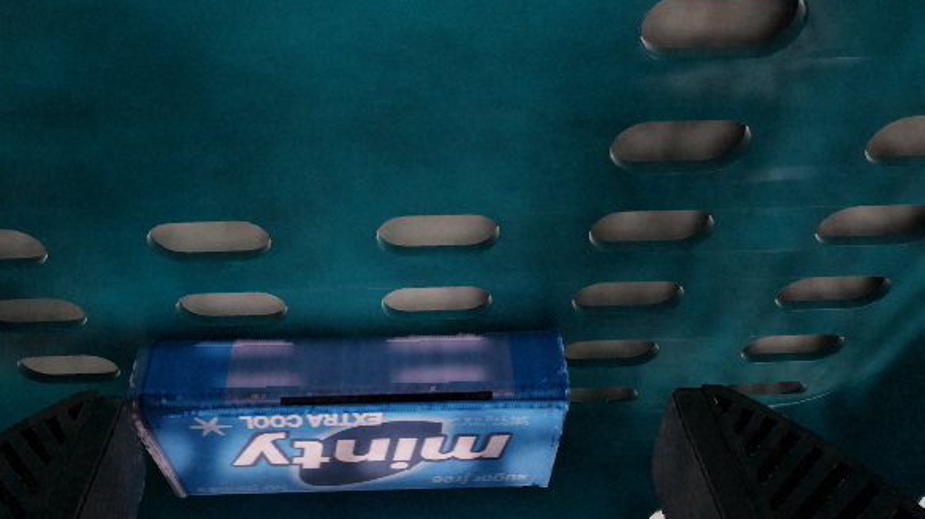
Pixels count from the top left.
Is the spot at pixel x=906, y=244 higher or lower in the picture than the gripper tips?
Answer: Higher
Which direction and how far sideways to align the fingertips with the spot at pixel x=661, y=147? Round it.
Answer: Right: 4cm
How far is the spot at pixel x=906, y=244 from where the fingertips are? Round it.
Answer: About 9cm
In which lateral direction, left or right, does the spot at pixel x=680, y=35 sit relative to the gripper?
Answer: Right
